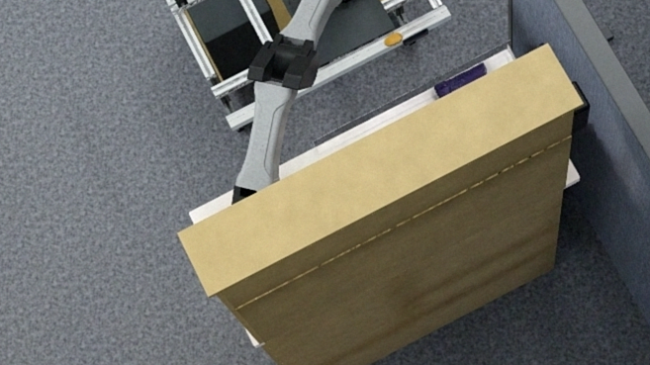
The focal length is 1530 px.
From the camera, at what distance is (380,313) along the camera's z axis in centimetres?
293.4

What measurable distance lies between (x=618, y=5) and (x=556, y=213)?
0.808 meters

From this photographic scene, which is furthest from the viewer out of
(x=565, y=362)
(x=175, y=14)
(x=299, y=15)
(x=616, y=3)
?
(x=616, y=3)

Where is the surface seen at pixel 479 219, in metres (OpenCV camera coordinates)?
(0.267, 0.063, 2.644)

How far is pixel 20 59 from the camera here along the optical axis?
3632mm

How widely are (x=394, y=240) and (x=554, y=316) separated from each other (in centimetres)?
91.5

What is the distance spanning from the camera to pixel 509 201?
2.630 metres

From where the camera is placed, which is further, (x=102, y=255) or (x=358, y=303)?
(x=102, y=255)

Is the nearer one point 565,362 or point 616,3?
point 565,362

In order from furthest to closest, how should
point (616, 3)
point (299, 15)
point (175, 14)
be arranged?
point (616, 3) > point (175, 14) > point (299, 15)

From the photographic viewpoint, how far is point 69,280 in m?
3.466

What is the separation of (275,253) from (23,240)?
1339mm

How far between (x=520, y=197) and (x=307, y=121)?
956 millimetres

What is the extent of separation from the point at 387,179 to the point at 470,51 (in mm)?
1241

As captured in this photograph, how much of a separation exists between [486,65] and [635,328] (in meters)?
0.802

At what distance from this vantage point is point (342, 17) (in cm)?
286.9

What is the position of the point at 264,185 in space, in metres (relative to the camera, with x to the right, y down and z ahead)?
(-0.100, 0.005, 2.538)

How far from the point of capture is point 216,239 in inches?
91.77

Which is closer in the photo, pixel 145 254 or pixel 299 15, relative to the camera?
pixel 299 15

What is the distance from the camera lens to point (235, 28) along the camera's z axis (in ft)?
10.540

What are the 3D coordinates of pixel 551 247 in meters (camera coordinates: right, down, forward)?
(0.466, 0.134, 3.137)

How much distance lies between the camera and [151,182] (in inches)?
138.13

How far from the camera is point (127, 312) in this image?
343.0cm
